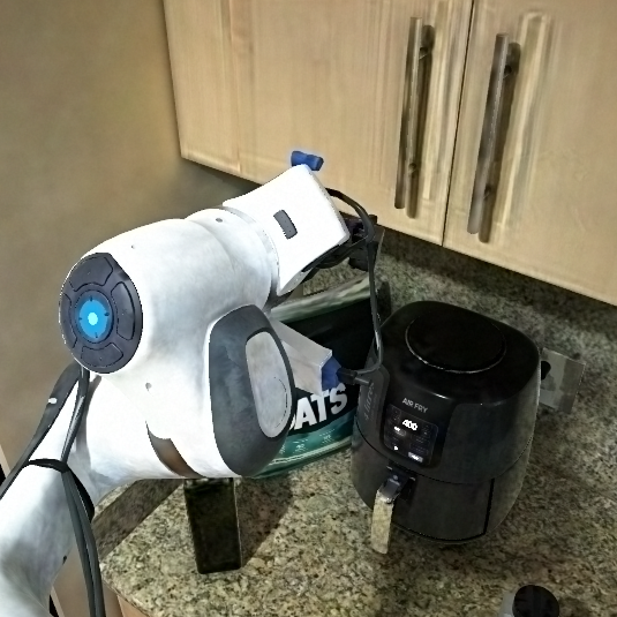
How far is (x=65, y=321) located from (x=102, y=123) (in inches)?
20.57

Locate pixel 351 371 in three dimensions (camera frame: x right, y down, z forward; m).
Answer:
(0.033, 0.050, 0.581)

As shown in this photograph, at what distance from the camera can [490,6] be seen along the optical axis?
2.246 feet

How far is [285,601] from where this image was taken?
1145mm

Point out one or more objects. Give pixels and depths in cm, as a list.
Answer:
- black air fryer [468, 415]: 104.6 cm
- dark green glass bottle [223, 532]: 111.8 cm

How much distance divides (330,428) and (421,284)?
29.8 cm

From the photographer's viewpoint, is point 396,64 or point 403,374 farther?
point 403,374

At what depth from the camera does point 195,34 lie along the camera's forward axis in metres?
0.911

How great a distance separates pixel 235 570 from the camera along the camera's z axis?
118.8 centimetres

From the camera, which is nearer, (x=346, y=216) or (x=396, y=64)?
(x=396, y=64)

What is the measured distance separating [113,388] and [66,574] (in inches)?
31.17

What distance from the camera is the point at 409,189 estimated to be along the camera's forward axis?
844mm

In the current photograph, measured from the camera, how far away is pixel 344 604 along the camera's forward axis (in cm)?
113.9

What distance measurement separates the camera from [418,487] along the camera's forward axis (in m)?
1.143

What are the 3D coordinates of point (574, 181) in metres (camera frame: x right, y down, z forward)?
(0.260, -0.124, 0.724)

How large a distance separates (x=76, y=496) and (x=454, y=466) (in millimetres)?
727

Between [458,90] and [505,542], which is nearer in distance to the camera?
[458,90]

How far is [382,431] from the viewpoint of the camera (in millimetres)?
1132
